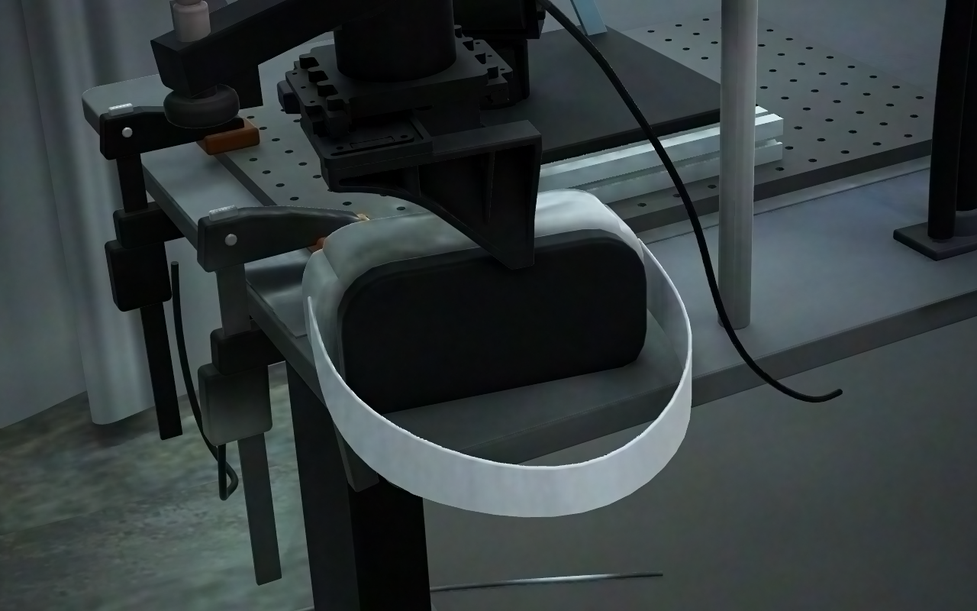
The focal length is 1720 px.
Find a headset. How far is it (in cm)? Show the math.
Location: (408, 304)
Opposite edges: (322, 391), (691, 331)
Span in the image = √((691 − 322)² + (391 − 331)²) = 374 px
Real span ≈ 19.0 cm
Depth = focal length × real span / span in the image = 1720 × 19.0 / 374 = 87.4 cm
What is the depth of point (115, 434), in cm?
276.8
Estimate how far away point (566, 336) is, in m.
0.877
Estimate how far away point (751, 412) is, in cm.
275.5
